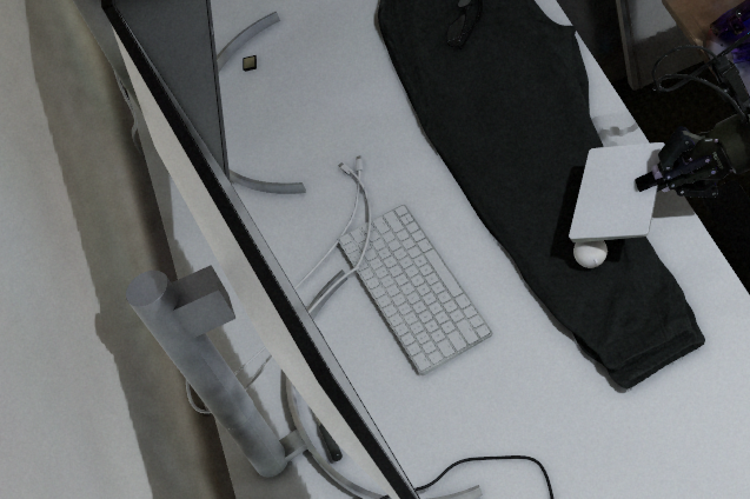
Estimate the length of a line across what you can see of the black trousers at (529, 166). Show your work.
True size ≈ 22.1 cm
Edge pixels: (466, 196), (597, 134)
Size in pixels = √((597 - 466)² + (196 - 134)²) = 145 px
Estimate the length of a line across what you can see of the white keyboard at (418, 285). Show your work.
True size ≈ 11.5 cm
Edge pixels: (380, 310), (448, 267)
Size in pixels = √((448 - 380)² + (310 - 267)²) = 80 px
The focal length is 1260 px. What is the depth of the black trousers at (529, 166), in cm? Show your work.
Depth = focal length · true size / size in pixels = 1260 · 22.1 / 145 = 192.0 cm
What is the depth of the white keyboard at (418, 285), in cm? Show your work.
Depth = focal length · true size / size in pixels = 1260 · 11.5 / 80 = 181.1 cm
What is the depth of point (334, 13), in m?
2.22
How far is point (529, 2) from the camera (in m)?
2.13
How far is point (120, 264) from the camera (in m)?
1.69
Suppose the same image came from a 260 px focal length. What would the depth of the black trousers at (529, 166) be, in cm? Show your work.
Depth = focal length · true size / size in pixels = 260 · 22.1 / 145 = 39.6 cm
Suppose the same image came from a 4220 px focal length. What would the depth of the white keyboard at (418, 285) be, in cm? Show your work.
Depth = focal length · true size / size in pixels = 4220 · 11.5 / 80 = 606.6 cm
